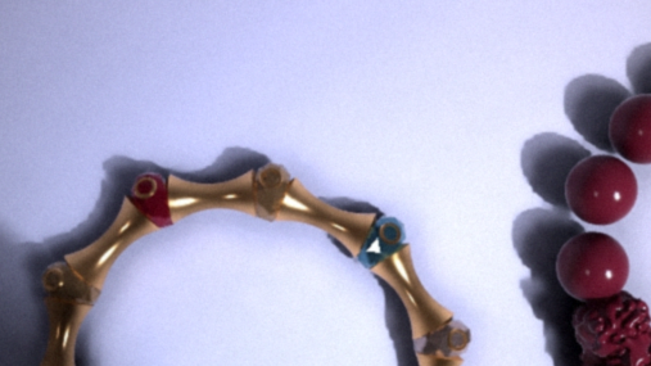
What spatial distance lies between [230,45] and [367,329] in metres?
0.055

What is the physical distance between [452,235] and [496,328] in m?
0.018

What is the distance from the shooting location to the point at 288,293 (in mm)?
157

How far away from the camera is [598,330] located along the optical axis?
0.476ft

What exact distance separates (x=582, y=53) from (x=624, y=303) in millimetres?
46

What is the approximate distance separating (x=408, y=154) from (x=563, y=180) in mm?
28

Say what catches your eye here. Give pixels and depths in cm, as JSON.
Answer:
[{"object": "dark red bead bracelet", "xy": [607, 335], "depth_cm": 14.5}]

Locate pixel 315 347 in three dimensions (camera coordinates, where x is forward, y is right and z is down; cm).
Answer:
(15.6, -0.2, 2.8)

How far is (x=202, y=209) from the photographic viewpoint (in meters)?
0.154

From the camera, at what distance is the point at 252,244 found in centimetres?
15.8

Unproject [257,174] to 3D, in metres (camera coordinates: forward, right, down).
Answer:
(0.153, -0.011, -0.001)

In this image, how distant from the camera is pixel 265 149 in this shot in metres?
0.160

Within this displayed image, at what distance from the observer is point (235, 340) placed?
0.156m

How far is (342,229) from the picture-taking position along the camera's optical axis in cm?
15.2

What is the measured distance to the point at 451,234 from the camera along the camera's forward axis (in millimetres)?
158
